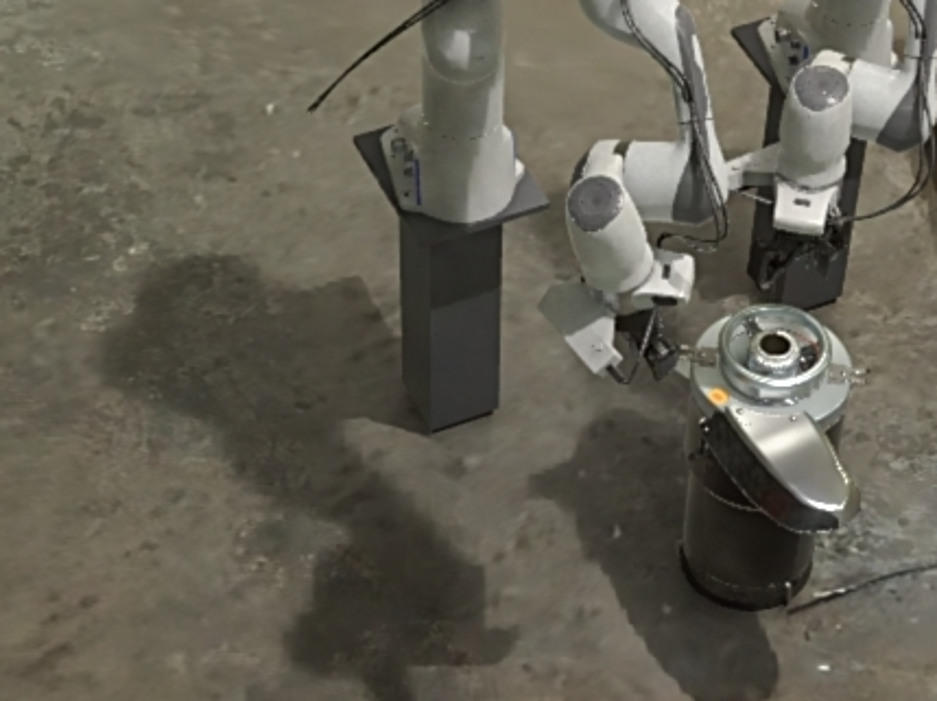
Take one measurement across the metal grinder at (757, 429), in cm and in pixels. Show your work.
True span ≈ 19.7 cm
Edges: (708, 445), (847, 401)
Span in pixels = sqrt((847 - 708)^2 + (445 - 401)^2) = 146 px
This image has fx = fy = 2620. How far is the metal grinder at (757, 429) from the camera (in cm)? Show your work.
Depth = focal length * true span / span in pixels = 2620 * 19.7 / 146 = 353.5 cm
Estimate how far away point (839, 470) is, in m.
3.445
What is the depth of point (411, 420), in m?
4.032
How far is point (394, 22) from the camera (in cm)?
465.1
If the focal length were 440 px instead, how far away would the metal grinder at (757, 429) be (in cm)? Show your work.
Depth = focal length * true span / span in pixels = 440 * 19.7 / 146 = 59.4 cm
